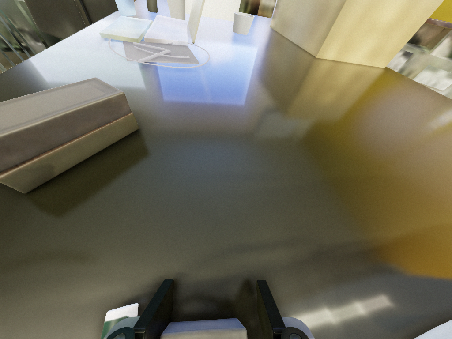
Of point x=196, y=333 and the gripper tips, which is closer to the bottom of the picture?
Point x=196, y=333.

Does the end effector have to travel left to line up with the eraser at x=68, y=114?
Yes.

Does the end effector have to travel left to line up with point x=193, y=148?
Yes.

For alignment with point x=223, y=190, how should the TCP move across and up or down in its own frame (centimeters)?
Right 0.5 centimeters / up 7.2 centimeters.

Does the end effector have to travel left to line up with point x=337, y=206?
No.

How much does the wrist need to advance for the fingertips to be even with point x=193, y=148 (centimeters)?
7.3 centimeters.

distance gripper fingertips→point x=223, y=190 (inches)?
3.4 inches.

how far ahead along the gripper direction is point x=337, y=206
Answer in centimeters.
6.0 centimeters.

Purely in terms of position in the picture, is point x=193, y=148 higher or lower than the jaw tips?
Higher.

